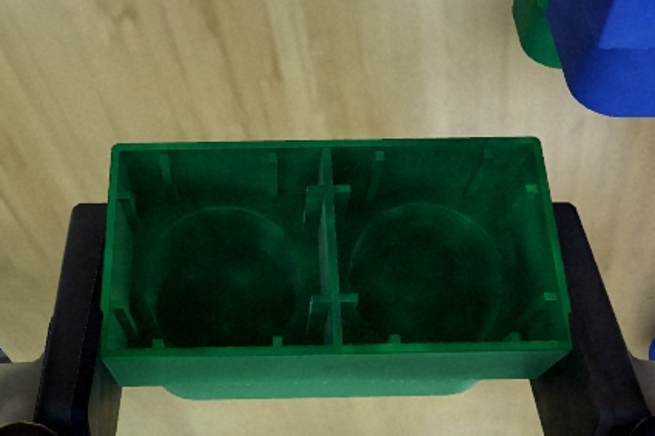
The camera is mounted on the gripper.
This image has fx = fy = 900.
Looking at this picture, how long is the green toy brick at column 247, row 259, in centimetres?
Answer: 6.4 centimetres
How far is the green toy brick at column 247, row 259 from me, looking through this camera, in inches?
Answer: 6.3 inches
